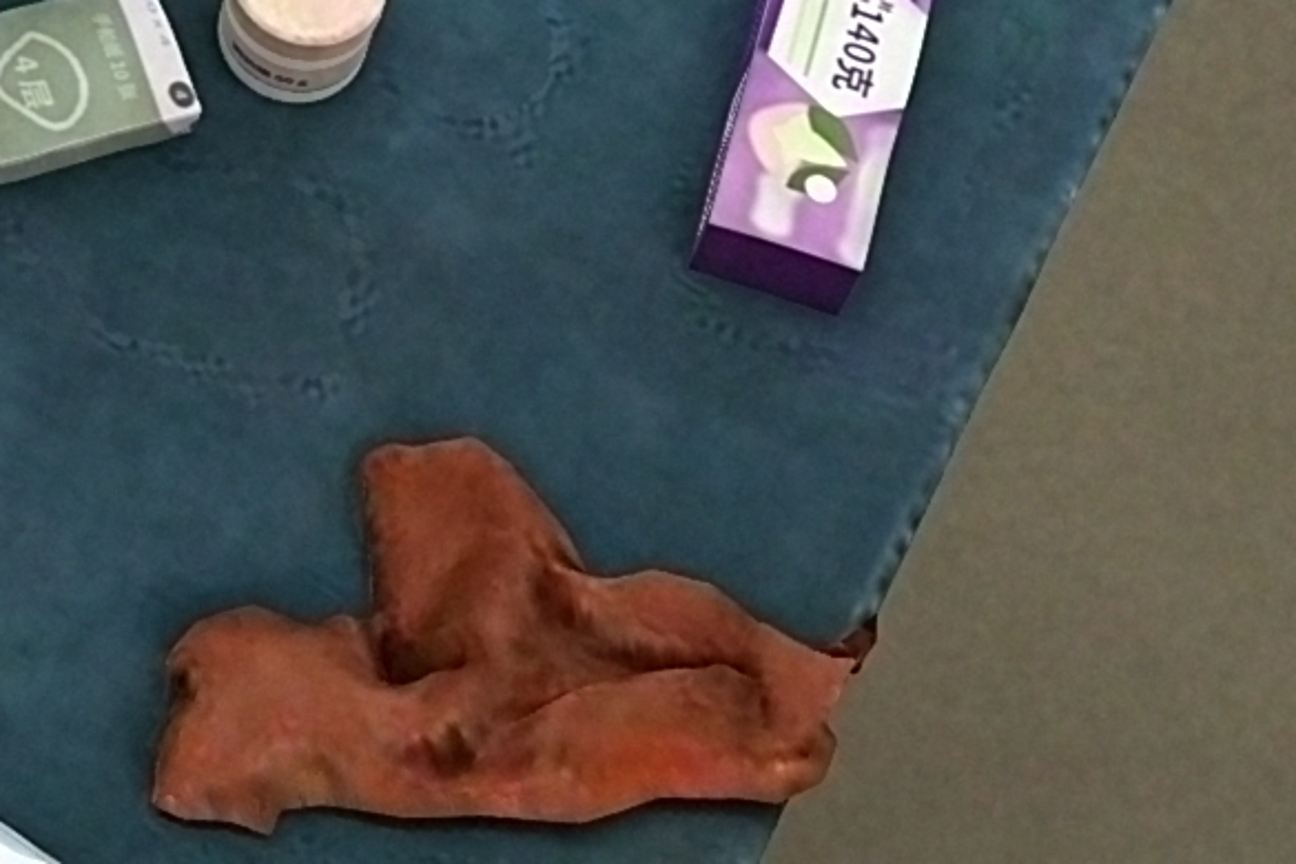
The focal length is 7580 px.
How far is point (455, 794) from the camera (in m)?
2.499
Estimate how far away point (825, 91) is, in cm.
262.4
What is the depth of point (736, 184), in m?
2.601
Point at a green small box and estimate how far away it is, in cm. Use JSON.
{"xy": [94, 96], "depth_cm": 259.5}
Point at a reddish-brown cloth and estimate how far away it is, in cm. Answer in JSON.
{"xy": [457, 619], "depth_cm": 252.0}
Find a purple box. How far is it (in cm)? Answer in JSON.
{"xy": [858, 78], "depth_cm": 262.9}
